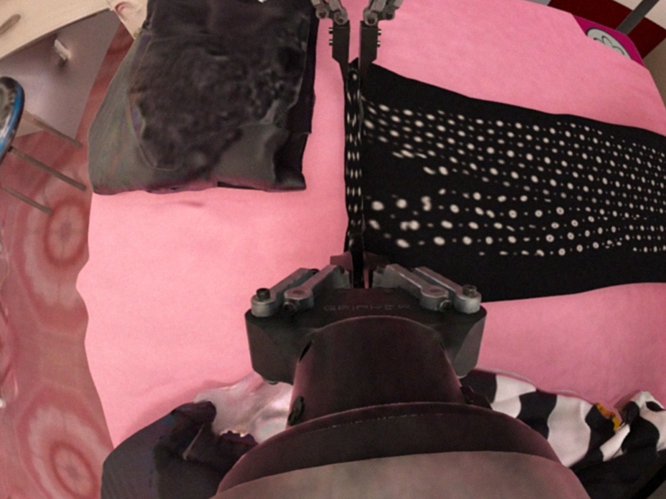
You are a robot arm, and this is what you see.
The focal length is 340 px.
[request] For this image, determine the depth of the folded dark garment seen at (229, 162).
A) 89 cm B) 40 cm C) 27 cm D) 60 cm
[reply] C
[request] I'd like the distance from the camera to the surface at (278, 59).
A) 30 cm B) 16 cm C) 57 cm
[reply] A
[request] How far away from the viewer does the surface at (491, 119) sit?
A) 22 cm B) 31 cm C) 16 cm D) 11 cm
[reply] B
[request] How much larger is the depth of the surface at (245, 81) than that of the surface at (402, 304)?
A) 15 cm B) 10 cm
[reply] A
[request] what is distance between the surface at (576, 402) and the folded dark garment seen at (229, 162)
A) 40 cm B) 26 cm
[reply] A
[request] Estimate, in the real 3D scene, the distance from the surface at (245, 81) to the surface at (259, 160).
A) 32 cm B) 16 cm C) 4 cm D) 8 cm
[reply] D
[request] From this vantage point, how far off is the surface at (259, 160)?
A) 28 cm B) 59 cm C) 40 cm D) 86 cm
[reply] A
